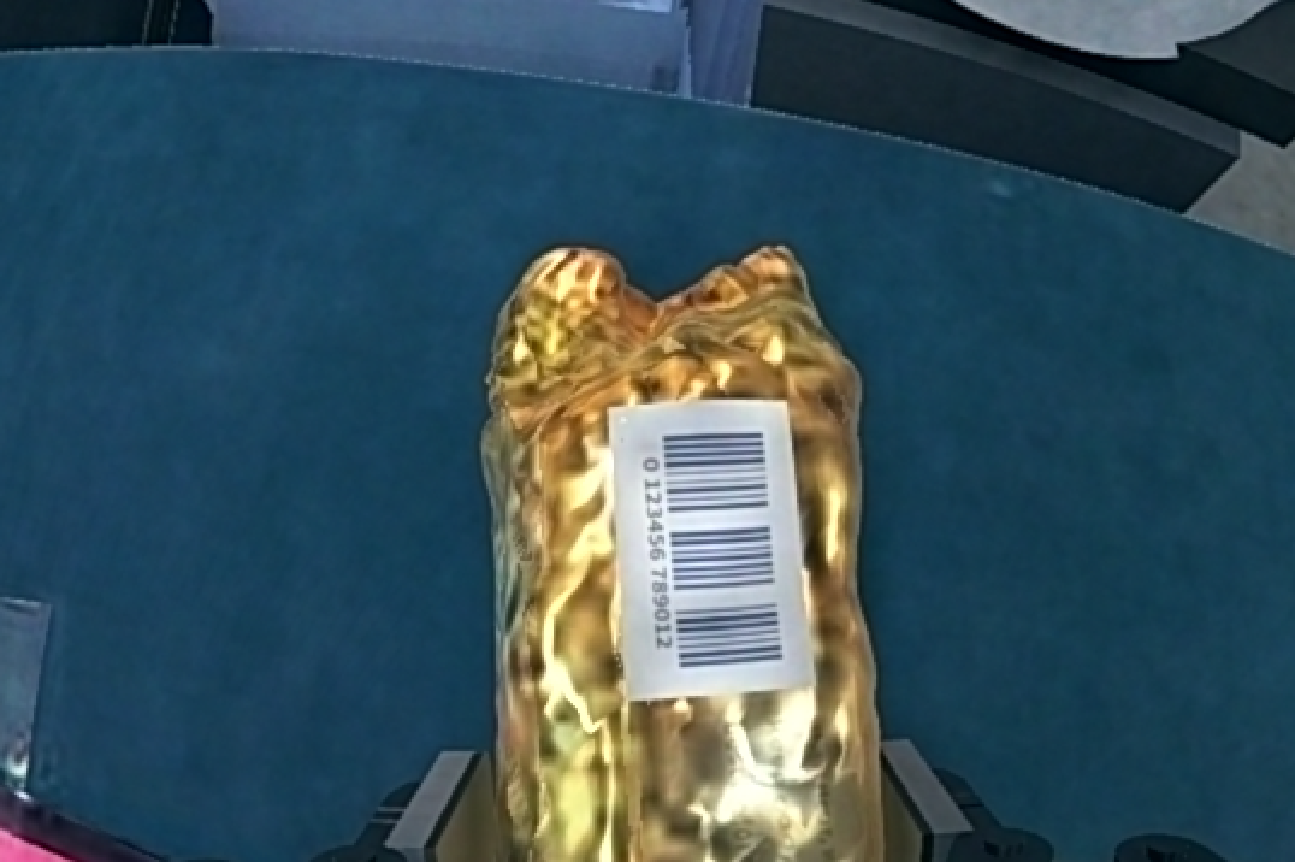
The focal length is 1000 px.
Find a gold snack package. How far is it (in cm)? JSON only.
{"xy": [677, 615], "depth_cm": 13.3}
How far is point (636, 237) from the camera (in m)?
0.23
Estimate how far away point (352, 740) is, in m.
0.20
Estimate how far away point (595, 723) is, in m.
0.13
